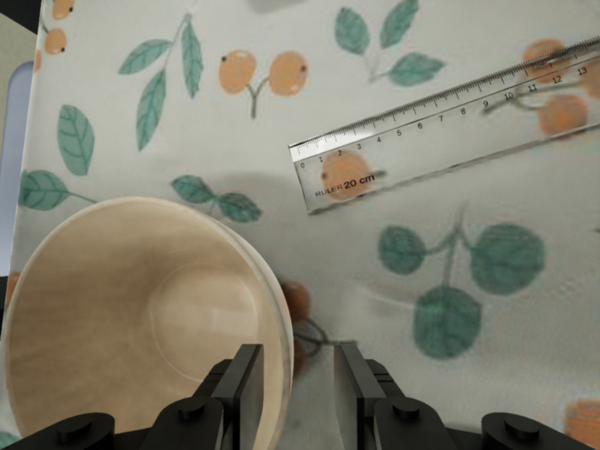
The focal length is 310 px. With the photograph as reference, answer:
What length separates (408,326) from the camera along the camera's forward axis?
147mm

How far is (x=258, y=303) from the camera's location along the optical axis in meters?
0.153

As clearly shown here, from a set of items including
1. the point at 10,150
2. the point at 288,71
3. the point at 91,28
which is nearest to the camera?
the point at 288,71

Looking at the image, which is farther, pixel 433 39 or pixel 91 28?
pixel 91 28

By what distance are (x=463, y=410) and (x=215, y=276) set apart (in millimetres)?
134

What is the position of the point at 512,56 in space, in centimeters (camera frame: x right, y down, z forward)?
(9.8, -7.8, 14.1)

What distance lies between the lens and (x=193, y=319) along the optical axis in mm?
161

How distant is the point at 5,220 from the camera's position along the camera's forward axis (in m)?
0.702

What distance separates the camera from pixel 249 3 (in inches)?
6.68

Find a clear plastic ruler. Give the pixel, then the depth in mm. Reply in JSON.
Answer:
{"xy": [561, 93], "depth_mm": 134}

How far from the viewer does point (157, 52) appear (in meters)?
0.181

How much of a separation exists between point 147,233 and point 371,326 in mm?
118

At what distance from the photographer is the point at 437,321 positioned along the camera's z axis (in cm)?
14.4

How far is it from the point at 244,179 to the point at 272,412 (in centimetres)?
11.1

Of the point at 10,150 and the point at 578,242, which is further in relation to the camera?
the point at 10,150

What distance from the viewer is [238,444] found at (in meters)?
0.066

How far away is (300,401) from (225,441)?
0.355 feet

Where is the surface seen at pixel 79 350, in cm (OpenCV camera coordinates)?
(-10.5, 6.0, 14.6)
